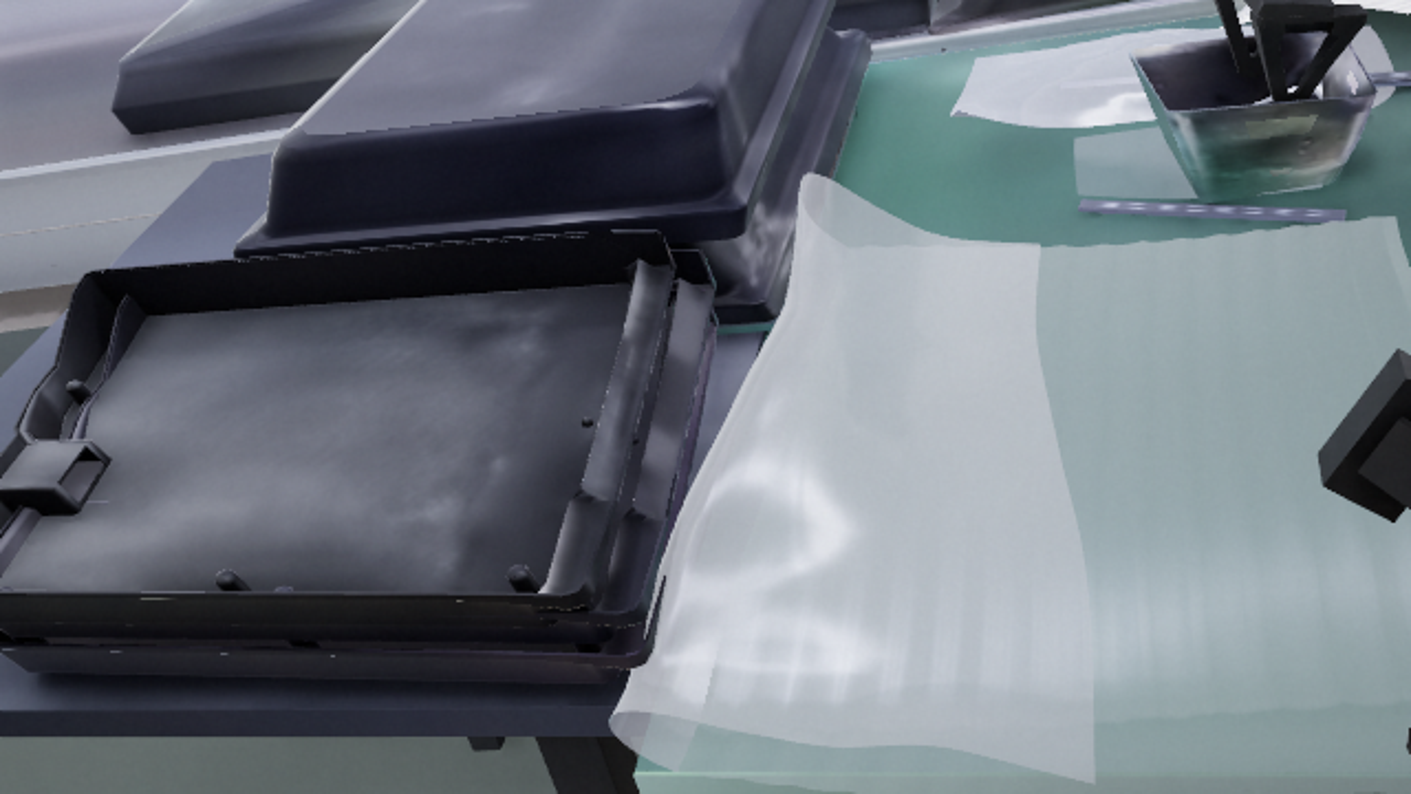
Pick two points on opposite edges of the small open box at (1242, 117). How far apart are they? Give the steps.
True size: about 13.2 cm
Edges: (1160, 126), (1373, 103)
Size in pixels = sqrt((1373 - 1160)^2 + (126 - 103)^2) = 214 px
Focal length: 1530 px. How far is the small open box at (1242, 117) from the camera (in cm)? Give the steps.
Distance = focal length * true size / size in pixels = 1530 * 13.2 / 214 = 94.4 cm
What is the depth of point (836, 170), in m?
1.164
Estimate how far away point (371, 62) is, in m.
1.096
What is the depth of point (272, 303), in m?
1.011
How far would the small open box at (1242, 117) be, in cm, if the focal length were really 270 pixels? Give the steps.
Distance = focal length * true size / size in pixels = 270 * 13.2 / 214 = 16.7 cm
